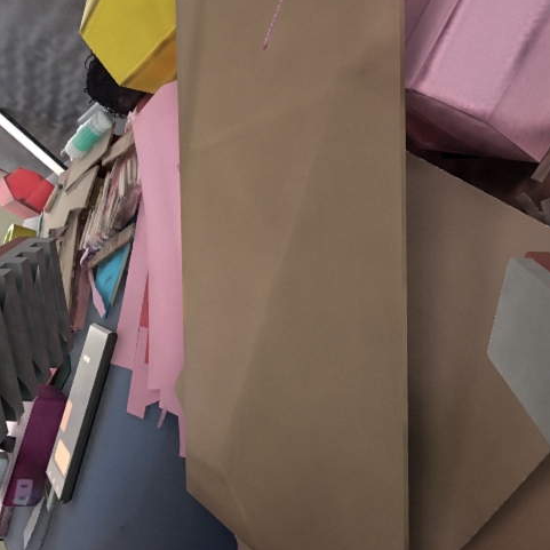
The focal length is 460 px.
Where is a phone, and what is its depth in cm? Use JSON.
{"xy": [79, 414], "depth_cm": 44.3}
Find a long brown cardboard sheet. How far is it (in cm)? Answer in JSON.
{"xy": [292, 319], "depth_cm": 19.1}
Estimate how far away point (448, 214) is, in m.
0.159
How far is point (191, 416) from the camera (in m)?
0.260
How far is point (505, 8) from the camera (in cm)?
13.2
